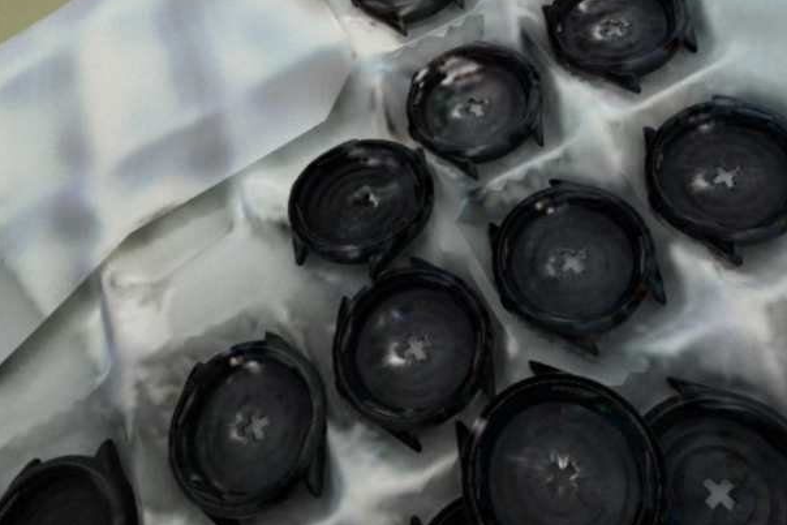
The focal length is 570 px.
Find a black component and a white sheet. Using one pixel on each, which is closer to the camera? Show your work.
Black component: pixel (498, 476), depth ≈ 13.7 cm
White sheet: pixel (155, 115), depth ≈ 21.2 cm
Depths: 13.7 < 21.2
Closer: black component
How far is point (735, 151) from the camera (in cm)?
17.1
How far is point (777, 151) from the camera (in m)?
0.168
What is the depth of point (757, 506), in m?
0.134
